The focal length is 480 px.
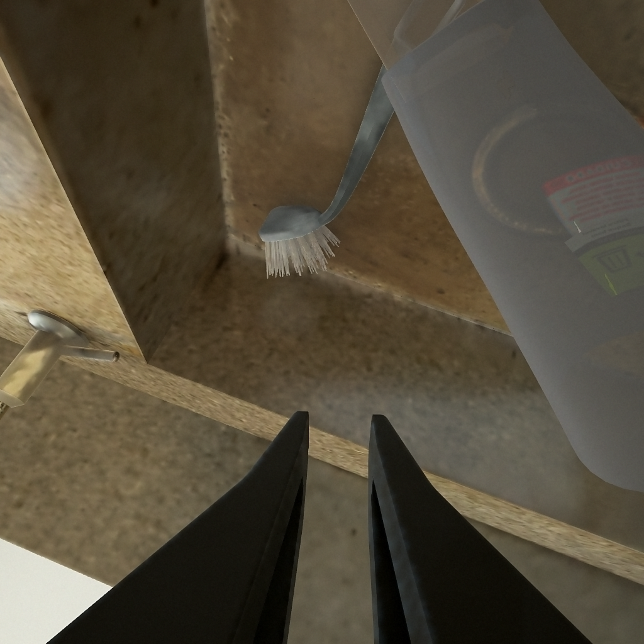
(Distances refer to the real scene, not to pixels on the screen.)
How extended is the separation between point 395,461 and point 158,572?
0.149ft

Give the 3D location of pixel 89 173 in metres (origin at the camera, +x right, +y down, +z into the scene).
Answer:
(-0.112, -0.072, 0.234)

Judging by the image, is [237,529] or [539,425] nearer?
[237,529]

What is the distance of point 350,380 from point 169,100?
0.230 meters

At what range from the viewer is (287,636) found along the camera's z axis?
0.096 m

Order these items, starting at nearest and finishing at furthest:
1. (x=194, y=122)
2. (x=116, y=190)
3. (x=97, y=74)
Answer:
(x=97, y=74), (x=116, y=190), (x=194, y=122)

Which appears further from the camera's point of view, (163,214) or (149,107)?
(163,214)

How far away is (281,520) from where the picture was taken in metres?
0.076

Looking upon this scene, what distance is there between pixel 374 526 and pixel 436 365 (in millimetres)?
307

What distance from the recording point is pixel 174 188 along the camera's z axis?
0.319 m

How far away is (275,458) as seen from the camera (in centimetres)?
8.8

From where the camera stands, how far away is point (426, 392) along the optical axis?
1.254ft

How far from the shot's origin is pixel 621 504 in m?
0.351

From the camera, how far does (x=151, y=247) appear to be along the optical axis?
1.039 ft

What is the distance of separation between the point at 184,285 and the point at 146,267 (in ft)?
0.228

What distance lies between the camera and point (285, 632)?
0.305ft

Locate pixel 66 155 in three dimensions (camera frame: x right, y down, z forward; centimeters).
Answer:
(-11.3, -7.4, 21.5)

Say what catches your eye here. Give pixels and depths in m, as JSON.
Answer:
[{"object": "grey dish brush", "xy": [293, 222], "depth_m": 0.355}]
